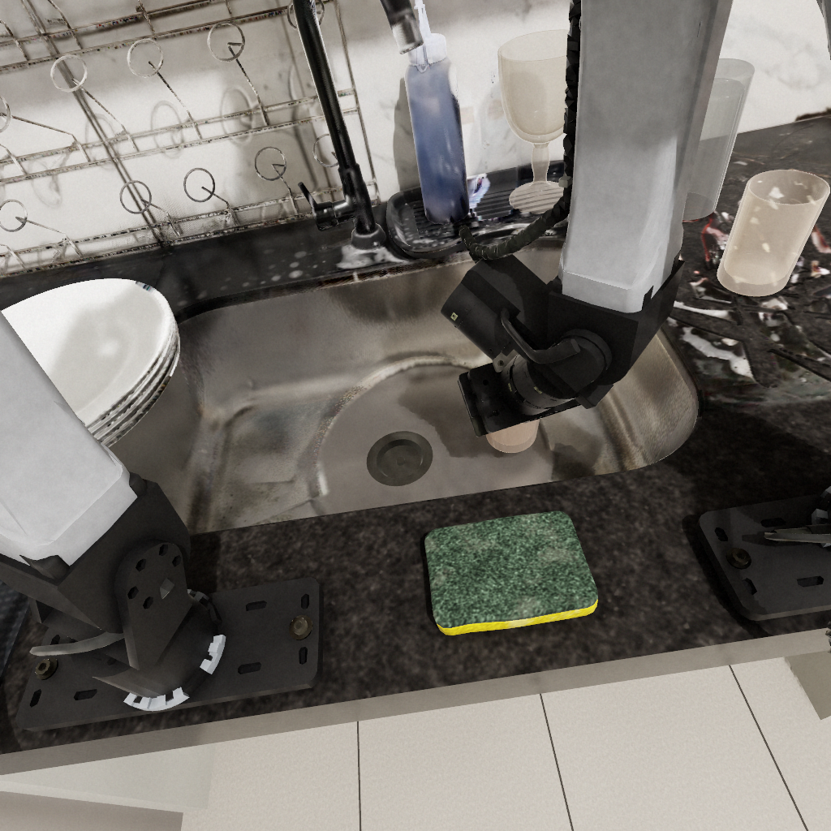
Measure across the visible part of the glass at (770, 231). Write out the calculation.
Actual size ≈ 6.4 cm
Opposite edges: (736, 215), (803, 247)
Size in the image = √((803 - 736)² + (247 - 215)²) = 74 px
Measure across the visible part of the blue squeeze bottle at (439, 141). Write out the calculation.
Actual size ≈ 5.7 cm
Opposite edges: (414, 145), (463, 138)
Size in the image = √((463 - 414)² + (145 - 138)²) = 49 px
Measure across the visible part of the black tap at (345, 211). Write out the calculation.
Actual size ≈ 7.2 cm
Opposite edges: (315, 223), (370, 202)
Size in the image = √((370 - 315)² + (223 - 202)²) = 59 px
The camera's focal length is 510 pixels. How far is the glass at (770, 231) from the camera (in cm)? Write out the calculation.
Depth = focal length × actual size / size in the image = 510 × 6.4 / 74 = 44.1 cm
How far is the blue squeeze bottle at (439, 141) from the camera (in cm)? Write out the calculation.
Depth = focal length × actual size / size in the image = 510 × 5.7 / 49 = 59.3 cm
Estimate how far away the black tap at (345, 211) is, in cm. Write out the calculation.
Depth = focal length × actual size / size in the image = 510 × 7.2 / 59 = 62.2 cm
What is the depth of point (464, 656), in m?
0.331
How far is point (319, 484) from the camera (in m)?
0.638
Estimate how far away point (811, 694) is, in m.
1.017
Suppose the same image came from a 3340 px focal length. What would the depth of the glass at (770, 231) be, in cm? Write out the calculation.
Depth = focal length × actual size / size in the image = 3340 × 6.4 / 74 = 288.9 cm
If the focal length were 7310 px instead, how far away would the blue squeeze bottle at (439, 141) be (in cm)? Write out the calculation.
Depth = focal length × actual size / size in the image = 7310 × 5.7 / 49 = 850.3 cm
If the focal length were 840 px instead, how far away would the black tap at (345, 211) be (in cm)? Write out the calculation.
Depth = focal length × actual size / size in the image = 840 × 7.2 / 59 = 102.5 cm
